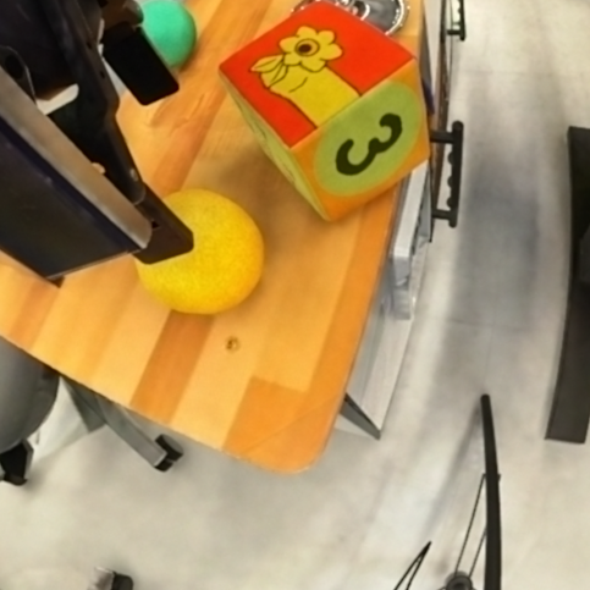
camera range to the colourful toy cube near <336, 88> (inches): 7.2
more remote of the spot at pixel <407, 539> and the spot at pixel <16, 145>: spot at pixel <407, 539>
lens-to-spot at pixel <18, 536> distance (inches): 31.4
the spot at pixel <582, 65> depth from viewpoint (inches): 33.9
range to the spot at pixel <382, 182> (inches): 9.2
d(the colourful toy cube near <336, 88>, the spot at pixel <18, 536>) (inches): 42.9
